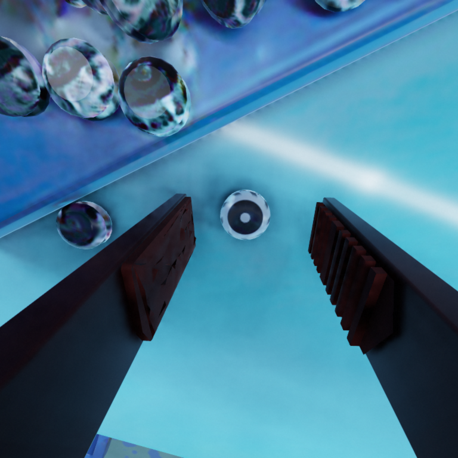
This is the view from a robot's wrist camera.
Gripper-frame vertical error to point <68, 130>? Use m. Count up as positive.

0.032

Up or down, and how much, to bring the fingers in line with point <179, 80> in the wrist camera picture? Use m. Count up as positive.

0.047

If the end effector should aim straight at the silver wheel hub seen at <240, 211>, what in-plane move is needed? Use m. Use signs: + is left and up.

(0.006, 0.000)

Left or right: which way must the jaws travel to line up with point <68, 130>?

left

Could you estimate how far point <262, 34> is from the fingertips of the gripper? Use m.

0.064

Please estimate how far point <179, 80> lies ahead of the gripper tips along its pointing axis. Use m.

0.005

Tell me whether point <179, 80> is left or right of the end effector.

left

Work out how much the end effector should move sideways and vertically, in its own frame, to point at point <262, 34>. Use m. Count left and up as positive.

(-0.002, 0.061)

